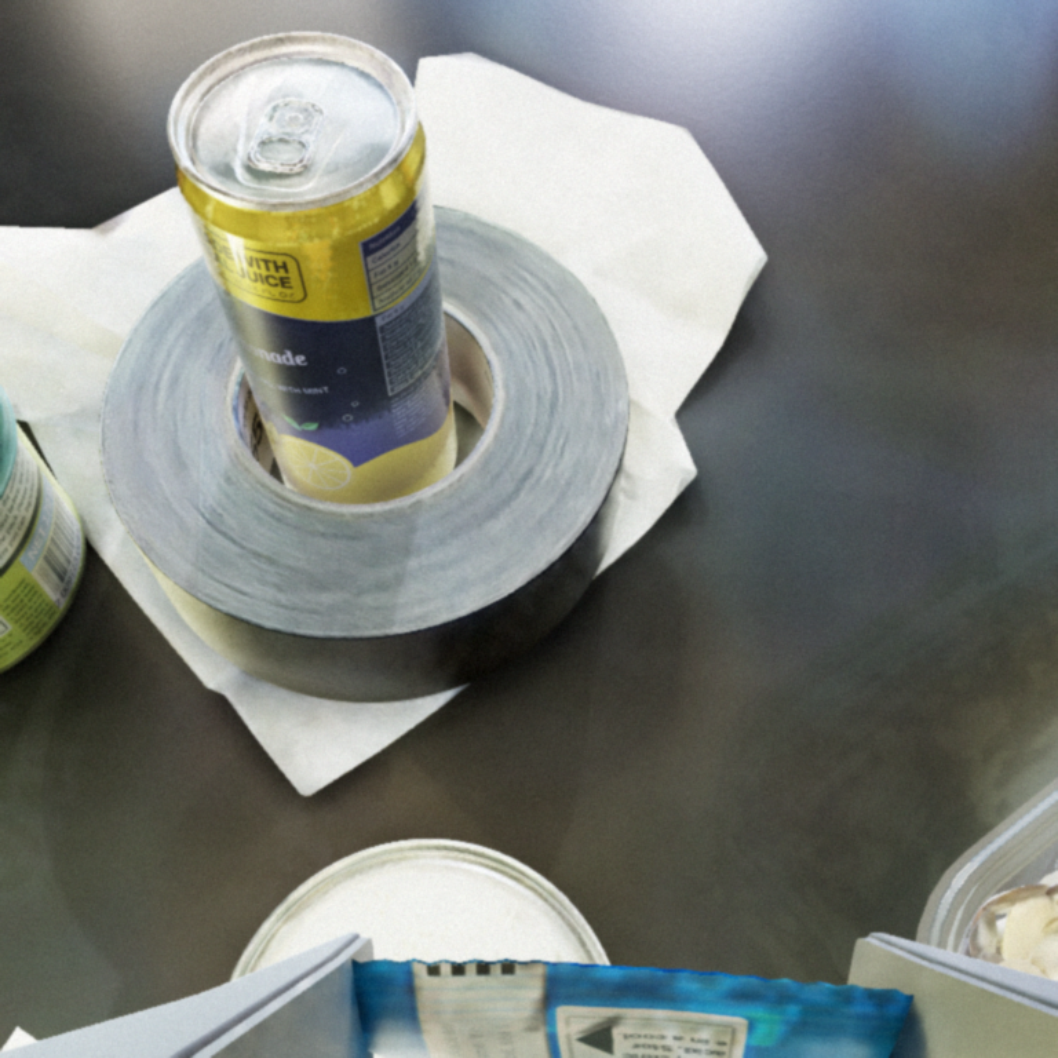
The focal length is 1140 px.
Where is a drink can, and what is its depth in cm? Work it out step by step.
Location: (369, 389)
Edge pixels: (216, 290), (436, 246)
Size in pixels = √((436 - 216)² + (290 - 246)²) = 224 px
Physical size ≈ 5.4 cm
Distance from the camera = focal length × physical size / size in pixels = 1140 × 5.4 / 224 = 27.5 cm
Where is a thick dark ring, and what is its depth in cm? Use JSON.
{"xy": [513, 325], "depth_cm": 34.7}
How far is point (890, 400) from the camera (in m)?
0.39
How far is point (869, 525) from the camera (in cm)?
36.6
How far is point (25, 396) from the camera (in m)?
0.39
